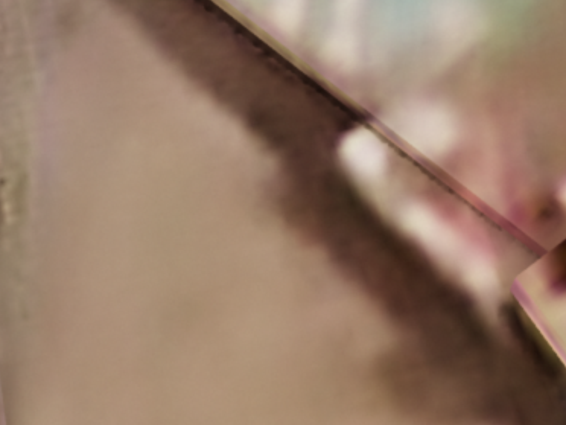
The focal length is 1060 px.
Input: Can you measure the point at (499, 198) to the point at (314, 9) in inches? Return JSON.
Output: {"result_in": 4.4}
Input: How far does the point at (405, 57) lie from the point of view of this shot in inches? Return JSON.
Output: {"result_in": 17.0}
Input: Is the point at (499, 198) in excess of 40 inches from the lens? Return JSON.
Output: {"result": false}
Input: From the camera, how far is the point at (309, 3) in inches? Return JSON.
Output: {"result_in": 17.4}
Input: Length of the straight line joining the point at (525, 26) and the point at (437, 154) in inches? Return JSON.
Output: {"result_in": 2.8}
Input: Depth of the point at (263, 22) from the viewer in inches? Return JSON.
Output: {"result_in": 17.3}
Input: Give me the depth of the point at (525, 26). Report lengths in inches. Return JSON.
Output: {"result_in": 17.2}
